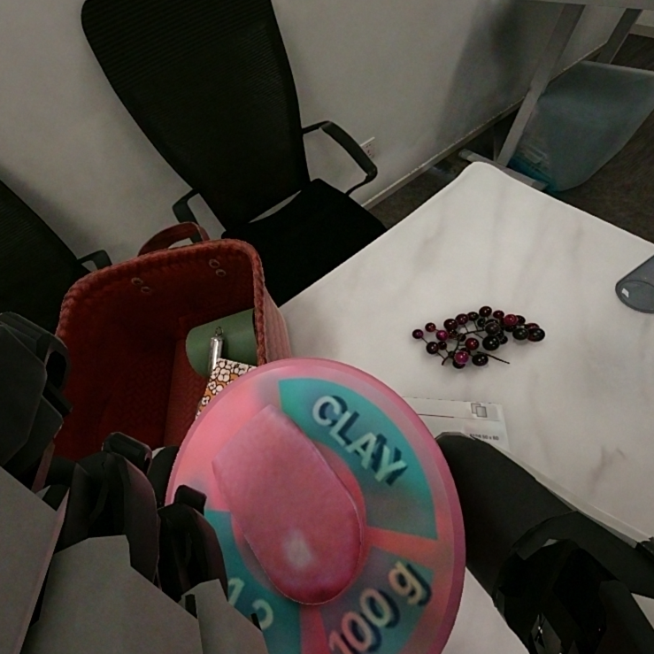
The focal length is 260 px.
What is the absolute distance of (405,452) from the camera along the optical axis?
62mm

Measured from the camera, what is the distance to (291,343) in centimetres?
44.1

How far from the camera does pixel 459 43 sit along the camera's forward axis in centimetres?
115.3

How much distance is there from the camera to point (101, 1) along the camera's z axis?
541 millimetres

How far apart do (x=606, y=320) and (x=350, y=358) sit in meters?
0.378

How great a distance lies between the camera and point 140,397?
37.9cm

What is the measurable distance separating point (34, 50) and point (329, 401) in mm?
989

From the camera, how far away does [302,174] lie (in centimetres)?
100.6

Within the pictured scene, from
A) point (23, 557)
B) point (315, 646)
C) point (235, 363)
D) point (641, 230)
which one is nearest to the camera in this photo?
point (23, 557)

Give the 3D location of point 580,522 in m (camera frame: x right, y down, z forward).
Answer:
(0.053, 0.041, 0.054)

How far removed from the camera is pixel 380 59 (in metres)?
0.997

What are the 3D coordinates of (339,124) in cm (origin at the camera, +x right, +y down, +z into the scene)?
(4.8, -83.4, 107.7)

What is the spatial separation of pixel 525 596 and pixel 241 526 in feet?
0.211

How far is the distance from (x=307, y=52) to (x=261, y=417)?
1190 mm

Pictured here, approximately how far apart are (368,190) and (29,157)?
1.300 metres

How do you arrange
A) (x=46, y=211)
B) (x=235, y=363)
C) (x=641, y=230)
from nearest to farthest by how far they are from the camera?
(x=235, y=363) < (x=46, y=211) < (x=641, y=230)

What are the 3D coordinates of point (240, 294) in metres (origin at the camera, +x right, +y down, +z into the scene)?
(-0.135, -0.051, 0.405)

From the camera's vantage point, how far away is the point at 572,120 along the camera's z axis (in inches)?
44.96

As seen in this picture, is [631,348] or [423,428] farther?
[631,348]

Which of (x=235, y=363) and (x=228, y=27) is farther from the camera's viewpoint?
(x=228, y=27)

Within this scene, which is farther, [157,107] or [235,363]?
[157,107]

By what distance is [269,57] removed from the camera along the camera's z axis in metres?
0.737

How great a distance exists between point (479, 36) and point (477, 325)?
5.251 feet
